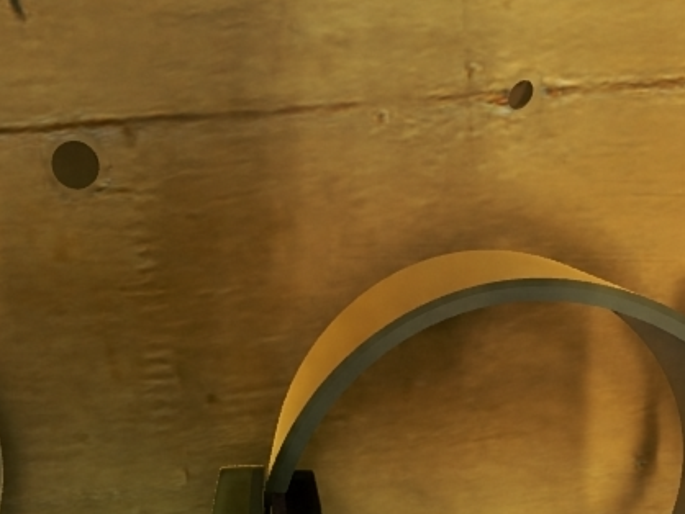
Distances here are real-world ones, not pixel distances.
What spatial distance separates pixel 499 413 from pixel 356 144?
64 mm

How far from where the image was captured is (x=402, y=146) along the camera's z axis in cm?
11.5

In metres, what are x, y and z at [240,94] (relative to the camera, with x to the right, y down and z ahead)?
(-0.021, -0.033, 0.111)

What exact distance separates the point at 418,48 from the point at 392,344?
2.49 inches

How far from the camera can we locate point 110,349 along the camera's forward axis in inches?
4.48

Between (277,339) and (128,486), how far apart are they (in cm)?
4.5

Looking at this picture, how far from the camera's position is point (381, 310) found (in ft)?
0.288

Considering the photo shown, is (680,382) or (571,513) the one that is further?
(571,513)

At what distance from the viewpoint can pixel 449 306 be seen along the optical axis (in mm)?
81

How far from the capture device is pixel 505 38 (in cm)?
11.5

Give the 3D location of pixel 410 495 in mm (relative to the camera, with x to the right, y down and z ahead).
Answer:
(14, 51, 124)

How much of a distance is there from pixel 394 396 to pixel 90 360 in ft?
0.209

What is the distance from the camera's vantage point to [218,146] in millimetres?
111

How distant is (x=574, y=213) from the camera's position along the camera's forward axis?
0.120 m

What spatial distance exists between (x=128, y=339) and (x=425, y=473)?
0.069 m

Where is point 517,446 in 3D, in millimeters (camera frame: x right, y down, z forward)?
(36, 40, 125)

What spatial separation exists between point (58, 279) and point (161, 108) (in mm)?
41

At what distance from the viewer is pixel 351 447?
12.2cm

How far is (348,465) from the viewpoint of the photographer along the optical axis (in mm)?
122
